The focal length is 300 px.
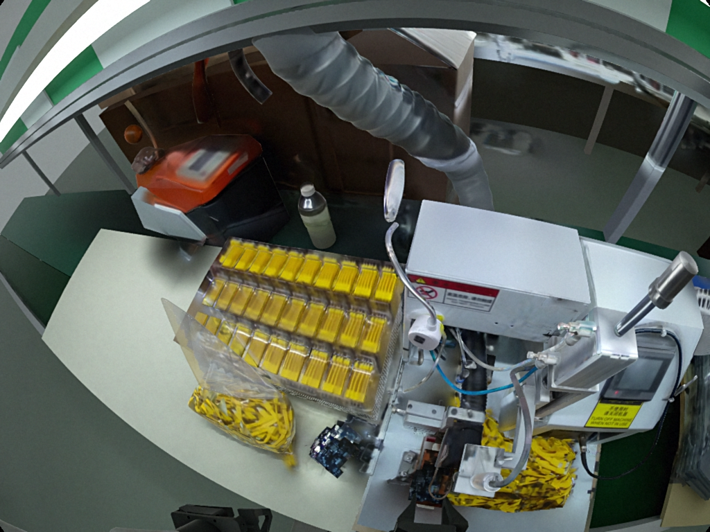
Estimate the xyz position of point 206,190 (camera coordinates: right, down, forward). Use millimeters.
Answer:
(-317, -160, 581)

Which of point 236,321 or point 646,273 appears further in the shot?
point 236,321

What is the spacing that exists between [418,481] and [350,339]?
0.811ft

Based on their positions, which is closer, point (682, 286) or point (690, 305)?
point (682, 286)

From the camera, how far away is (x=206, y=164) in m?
0.616

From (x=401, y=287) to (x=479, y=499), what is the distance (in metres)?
0.377

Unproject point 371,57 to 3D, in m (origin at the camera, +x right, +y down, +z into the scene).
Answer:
(0.036, -0.460, 0.558)

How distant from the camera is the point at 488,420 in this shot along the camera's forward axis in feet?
1.360

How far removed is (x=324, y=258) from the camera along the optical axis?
1.830 ft

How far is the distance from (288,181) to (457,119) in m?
0.541

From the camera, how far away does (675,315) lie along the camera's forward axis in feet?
0.684

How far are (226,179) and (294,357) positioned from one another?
42.0 cm

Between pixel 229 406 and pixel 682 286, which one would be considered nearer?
pixel 682 286

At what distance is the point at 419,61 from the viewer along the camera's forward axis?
1.685ft

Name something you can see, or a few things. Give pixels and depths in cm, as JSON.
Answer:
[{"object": "clear bottle", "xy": [316, 220], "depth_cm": 67.5}, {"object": "white short cylinder", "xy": [425, 335], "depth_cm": 32.7}, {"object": "dark blue circuit board", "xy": [340, 451], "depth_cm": 41.6}, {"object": "orange black case", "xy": [234, 172], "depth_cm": 63.0}]

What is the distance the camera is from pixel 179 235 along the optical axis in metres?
0.728

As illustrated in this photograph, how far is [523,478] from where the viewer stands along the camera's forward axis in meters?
0.334

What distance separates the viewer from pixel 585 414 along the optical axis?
26.2cm
